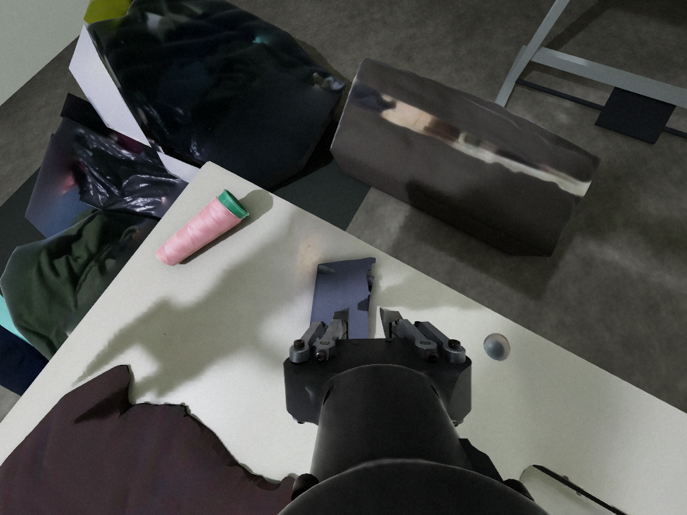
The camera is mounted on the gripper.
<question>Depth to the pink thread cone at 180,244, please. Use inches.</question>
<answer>About 10.0 inches</answer>
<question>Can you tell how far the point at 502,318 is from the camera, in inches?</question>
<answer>About 9.6 inches</answer>
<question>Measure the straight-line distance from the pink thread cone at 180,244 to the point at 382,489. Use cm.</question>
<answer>About 29.3 centimeters</answer>
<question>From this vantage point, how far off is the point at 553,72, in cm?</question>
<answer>About 128.4 centimeters</answer>
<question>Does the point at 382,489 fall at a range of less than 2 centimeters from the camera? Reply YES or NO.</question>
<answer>NO</answer>
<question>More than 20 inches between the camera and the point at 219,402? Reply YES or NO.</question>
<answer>NO</answer>
